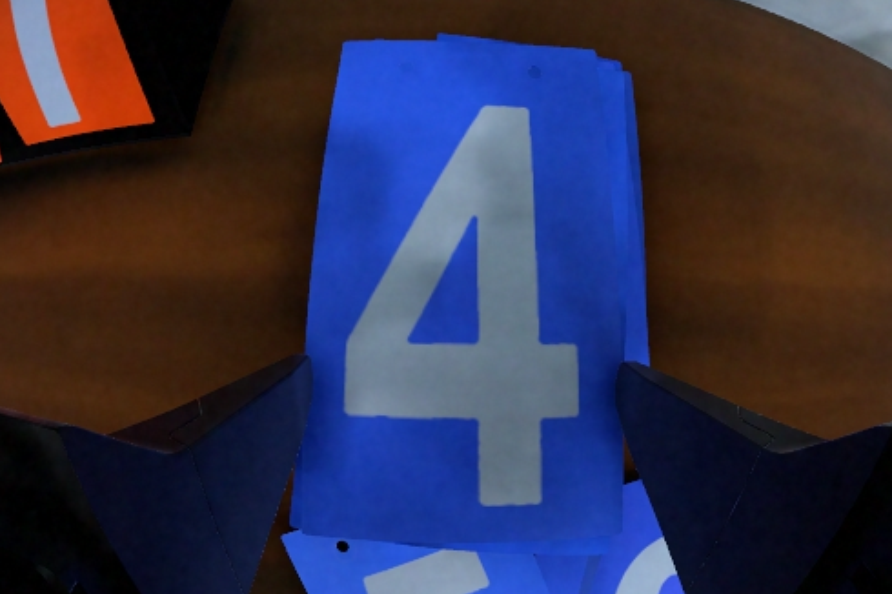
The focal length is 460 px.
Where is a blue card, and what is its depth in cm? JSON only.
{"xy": [435, 246], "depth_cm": 11.6}
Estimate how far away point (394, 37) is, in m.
0.182
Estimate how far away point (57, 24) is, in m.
0.105
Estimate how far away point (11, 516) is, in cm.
3.5
